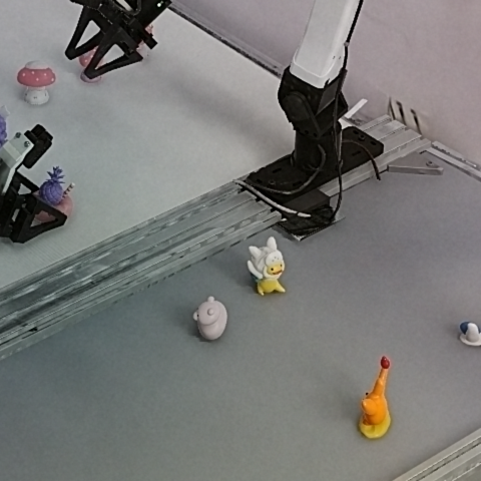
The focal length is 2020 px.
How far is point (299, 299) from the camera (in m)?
2.579
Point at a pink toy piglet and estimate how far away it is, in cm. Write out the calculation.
Location: (206, 319)
Endpoints: (198, 306), (223, 331)
Span in pixels = √((223 − 198)² + (331 − 306)²) = 35 px
Physical span ≈ 4.4 cm
Depth = focal length × physical span / span in pixels = 2020 × 4.4 / 35 = 253.9 cm
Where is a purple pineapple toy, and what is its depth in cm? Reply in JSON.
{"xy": [60, 201], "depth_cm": 270.9}
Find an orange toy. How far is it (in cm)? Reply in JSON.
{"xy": [371, 420], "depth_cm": 236.1}
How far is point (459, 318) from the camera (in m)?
2.549
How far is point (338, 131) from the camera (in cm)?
273.3
